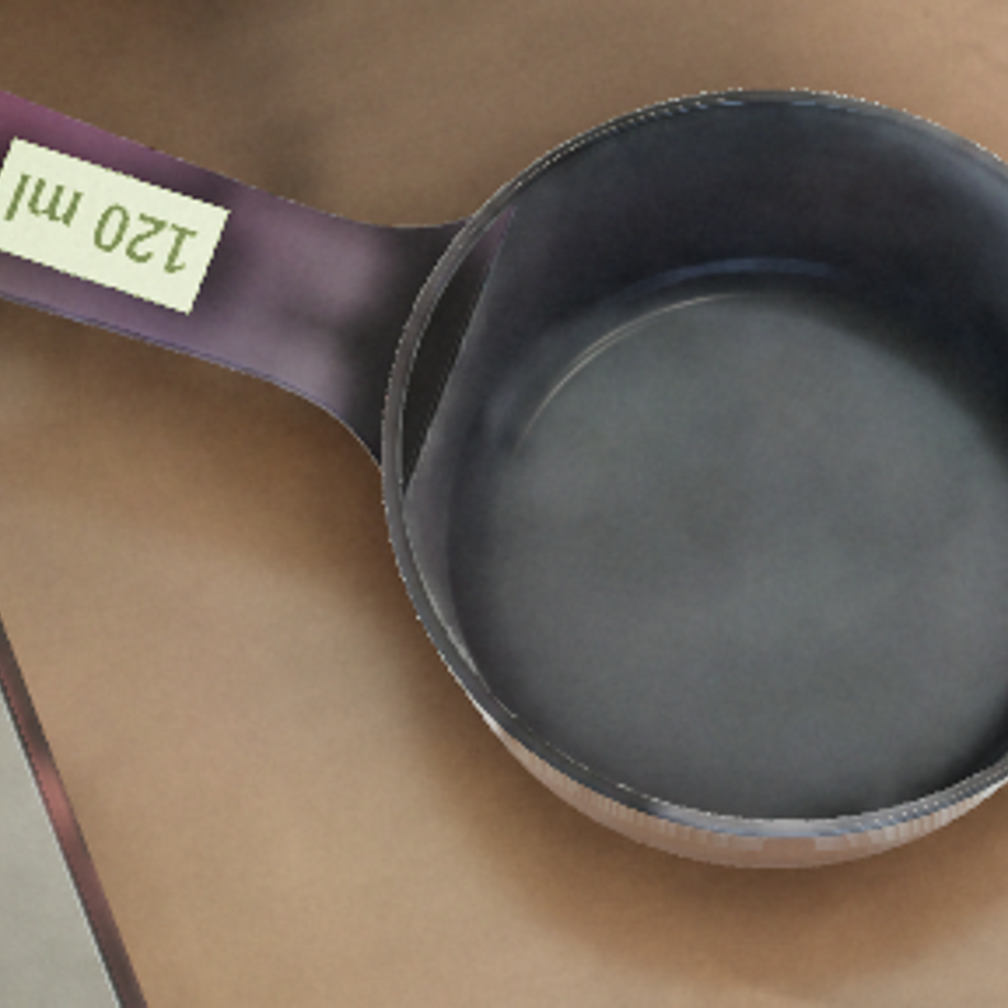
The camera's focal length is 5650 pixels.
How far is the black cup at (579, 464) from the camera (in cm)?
60.0
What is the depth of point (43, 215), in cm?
59.4
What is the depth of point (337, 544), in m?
0.63
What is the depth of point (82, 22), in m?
0.64
